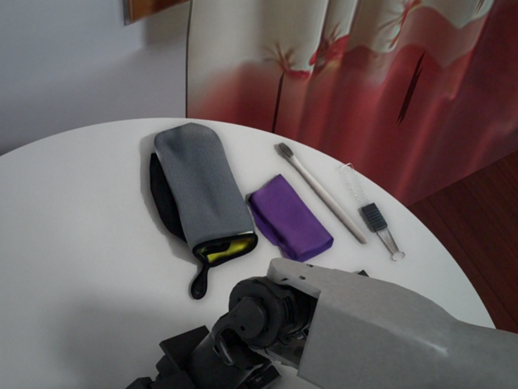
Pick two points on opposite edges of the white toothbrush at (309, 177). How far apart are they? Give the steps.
True size ≈ 16.8 cm
Opposite edges: (279, 142), (366, 243)
Size in the image = √((366 − 279)² + (243 − 142)²) = 133 px
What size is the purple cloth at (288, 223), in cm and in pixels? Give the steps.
True size ≈ 10.7 cm
Opposite edges: (260, 189), (314, 256)
Size in the image = √((314 − 260)² + (256 − 189)²) = 86 px
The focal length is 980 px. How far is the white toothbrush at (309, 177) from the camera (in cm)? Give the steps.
Distance = focal length × true size ÷ size in the image = 980 × 16.8 ÷ 133 = 123.8 cm
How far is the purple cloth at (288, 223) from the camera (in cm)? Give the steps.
Distance = focal length × true size ÷ size in the image = 980 × 10.7 ÷ 86 = 121.9 cm
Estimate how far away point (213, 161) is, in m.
1.20
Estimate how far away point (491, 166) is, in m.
2.12
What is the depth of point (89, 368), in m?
1.09
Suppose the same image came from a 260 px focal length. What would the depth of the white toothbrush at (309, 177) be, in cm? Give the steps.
Distance = focal length × true size ÷ size in the image = 260 × 16.8 ÷ 133 = 32.8 cm
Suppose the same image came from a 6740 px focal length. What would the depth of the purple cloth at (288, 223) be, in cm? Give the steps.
Distance = focal length × true size ÷ size in the image = 6740 × 10.7 ÷ 86 = 838.6 cm
